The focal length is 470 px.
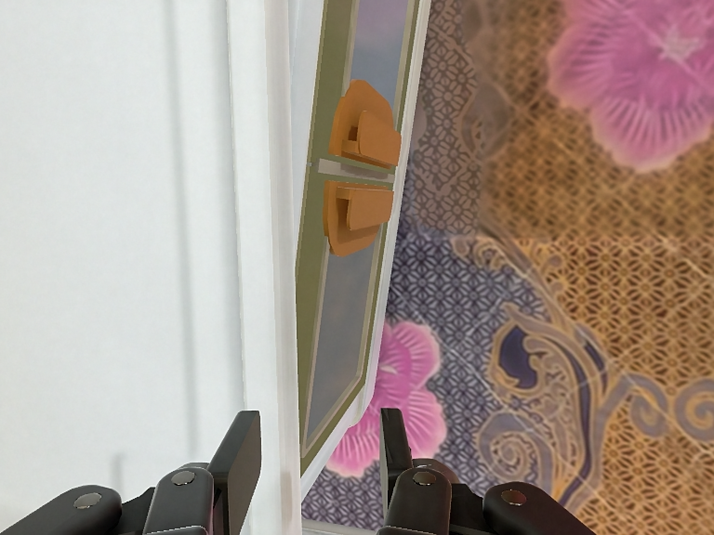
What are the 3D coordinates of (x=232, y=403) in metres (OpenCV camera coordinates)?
(-0.055, 0.060, 0.209)

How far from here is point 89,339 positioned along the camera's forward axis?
226 millimetres

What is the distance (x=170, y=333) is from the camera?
21.3 cm

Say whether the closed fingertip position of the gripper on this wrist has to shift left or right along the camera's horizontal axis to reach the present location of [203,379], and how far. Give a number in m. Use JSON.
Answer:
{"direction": "left", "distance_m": 0.057}

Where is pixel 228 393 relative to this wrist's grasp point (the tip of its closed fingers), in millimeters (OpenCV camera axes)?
(-45, 2, 57)

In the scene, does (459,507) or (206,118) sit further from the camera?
(206,118)

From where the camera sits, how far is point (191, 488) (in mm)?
101

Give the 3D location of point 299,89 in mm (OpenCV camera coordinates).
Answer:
(-24, -75, 199)

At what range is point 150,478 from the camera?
22.8 cm

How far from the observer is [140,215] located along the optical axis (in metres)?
0.208

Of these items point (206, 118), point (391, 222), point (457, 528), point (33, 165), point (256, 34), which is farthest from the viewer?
point (391, 222)

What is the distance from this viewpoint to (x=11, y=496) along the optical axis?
25.7cm

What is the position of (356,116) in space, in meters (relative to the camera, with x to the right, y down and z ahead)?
(0.000, -0.089, 0.277)

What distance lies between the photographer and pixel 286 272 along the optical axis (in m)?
0.193

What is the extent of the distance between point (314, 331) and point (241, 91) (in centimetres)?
14.7

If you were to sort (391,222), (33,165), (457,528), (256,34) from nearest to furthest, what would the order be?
(457,528) → (256,34) → (33,165) → (391,222)

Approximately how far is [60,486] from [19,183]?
0.156 meters

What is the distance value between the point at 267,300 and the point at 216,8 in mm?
116

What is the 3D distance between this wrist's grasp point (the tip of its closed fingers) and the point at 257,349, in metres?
0.052

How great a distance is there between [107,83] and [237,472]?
0.174m

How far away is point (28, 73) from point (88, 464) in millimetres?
190

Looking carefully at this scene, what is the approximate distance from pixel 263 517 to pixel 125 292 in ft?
0.385

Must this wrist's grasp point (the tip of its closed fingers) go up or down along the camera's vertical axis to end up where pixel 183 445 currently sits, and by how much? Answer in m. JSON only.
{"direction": "down", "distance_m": 0.029}

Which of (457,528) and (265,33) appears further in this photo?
(265,33)

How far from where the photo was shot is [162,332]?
21.4cm

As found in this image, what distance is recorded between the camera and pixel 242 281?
188 millimetres

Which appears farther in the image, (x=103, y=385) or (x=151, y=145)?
(x=103, y=385)
